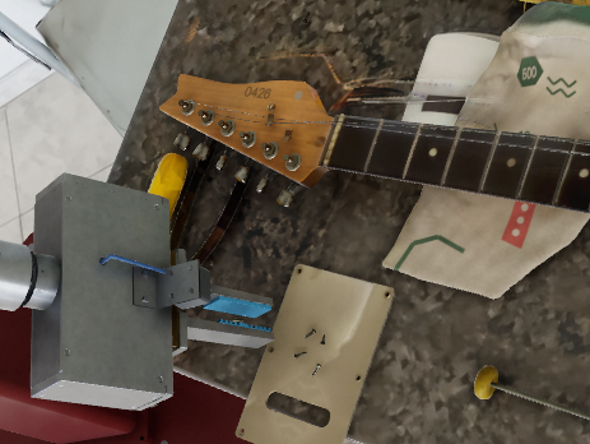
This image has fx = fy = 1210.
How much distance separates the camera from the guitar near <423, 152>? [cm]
Approximately 81.8 cm
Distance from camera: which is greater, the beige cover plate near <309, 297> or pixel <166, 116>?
Pixel <166, 116>
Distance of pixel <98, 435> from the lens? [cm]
Approximately 151.8 cm
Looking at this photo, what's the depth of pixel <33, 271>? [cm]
Approximately 79.4 cm
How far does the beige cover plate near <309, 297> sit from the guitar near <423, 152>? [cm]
Approximately 15.6 cm
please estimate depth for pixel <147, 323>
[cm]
Approximately 80.1 cm
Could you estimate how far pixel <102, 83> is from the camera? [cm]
Approximately 159.6 cm
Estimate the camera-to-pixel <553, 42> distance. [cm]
Approximately 80.3 cm
